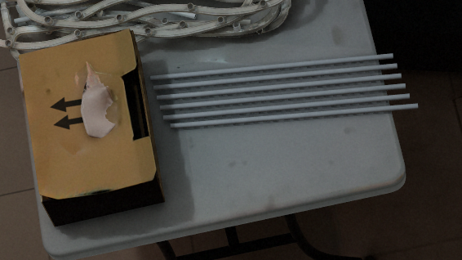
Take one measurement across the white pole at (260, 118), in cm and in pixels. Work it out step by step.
Actual size ≈ 49.7 cm
Endpoints: (170, 126), (417, 106)
Size in pixels = √((417 - 170)² + (126 - 106)²) = 248 px
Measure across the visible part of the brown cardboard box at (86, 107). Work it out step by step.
Actual size ≈ 34.8 cm
Endpoints: (75, 40), (105, 215)
Size in pixels = √((105 - 75)² + (215 - 40)²) = 178 px
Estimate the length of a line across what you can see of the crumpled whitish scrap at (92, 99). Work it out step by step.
Actual size ≈ 5.9 cm
Endpoints: (81, 101), (112, 97)
Size in pixels = √((112 - 81)² + (101 - 97)²) = 31 px
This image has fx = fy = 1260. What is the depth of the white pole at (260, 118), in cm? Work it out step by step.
Distance = focal length · actual size / size in pixels = 1260 · 49.7 / 248 = 252.5 cm
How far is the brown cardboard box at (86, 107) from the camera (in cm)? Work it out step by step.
Distance = focal length · actual size / size in pixels = 1260 · 34.8 / 178 = 246.3 cm
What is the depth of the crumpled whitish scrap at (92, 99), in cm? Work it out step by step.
Distance = focal length · actual size / size in pixels = 1260 · 5.9 / 31 = 239.8 cm
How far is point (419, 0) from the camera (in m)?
3.136
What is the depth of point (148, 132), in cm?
243.6
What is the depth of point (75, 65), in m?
2.457
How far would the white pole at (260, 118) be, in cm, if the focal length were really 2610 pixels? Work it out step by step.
Distance = focal length · actual size / size in pixels = 2610 · 49.7 / 248 = 523.1 cm
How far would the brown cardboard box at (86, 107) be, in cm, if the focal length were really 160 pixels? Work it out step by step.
Distance = focal length · actual size / size in pixels = 160 · 34.8 / 178 = 31.3 cm
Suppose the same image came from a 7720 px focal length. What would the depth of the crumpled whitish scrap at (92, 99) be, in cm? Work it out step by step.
Distance = focal length · actual size / size in pixels = 7720 · 5.9 / 31 = 1469.3 cm
